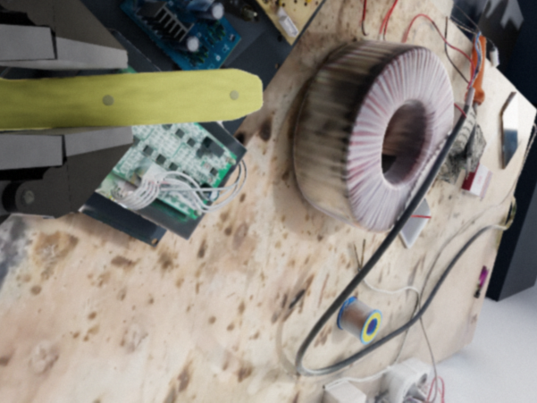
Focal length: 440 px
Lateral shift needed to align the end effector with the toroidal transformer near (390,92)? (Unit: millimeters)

124 to the right

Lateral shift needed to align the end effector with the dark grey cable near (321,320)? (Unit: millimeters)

56 to the right

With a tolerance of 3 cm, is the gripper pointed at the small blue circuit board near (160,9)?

no

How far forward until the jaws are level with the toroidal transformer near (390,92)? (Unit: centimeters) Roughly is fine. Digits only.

28

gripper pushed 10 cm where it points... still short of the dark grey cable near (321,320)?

yes

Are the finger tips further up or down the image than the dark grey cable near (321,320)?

up

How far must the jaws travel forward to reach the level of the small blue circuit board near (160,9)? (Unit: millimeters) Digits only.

110

